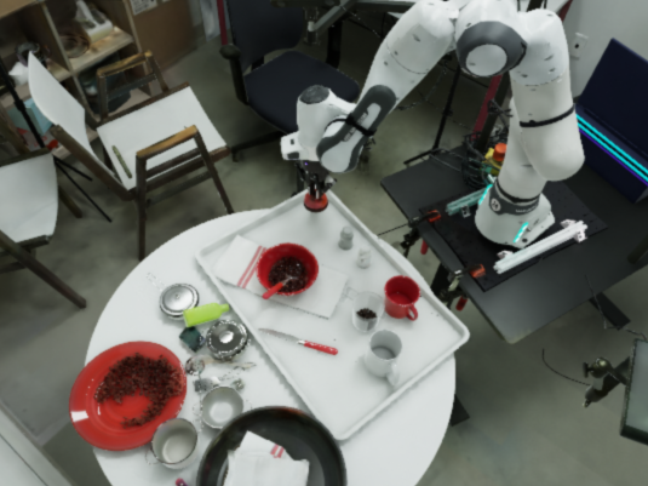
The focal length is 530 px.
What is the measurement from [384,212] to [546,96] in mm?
1519

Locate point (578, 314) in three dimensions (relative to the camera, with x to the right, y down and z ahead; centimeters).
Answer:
(109.4, 30.8, 223.8)

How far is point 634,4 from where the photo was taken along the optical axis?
236.8cm

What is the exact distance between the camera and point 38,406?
6.354ft

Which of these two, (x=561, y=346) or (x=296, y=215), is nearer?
(x=296, y=215)

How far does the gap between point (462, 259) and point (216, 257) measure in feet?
2.217

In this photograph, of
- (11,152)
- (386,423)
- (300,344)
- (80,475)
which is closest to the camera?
(386,423)

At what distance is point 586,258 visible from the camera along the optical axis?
144.2 cm

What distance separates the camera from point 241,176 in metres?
2.632

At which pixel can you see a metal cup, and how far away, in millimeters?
[181, 451], 1171 millimeters

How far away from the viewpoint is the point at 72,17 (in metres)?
2.496

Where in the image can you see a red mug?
(397, 301)

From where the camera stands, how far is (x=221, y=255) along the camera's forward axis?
1.475 meters

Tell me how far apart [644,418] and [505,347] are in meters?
1.485

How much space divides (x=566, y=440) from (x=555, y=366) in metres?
0.291

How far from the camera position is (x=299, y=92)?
95.17 inches

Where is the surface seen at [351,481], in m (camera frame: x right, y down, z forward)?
(0.061, 0.523, 1.146)

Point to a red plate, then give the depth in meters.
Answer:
[87, 410], 1.204 meters

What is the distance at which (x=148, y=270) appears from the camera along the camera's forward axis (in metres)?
1.443

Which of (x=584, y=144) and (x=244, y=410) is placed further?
(x=584, y=144)
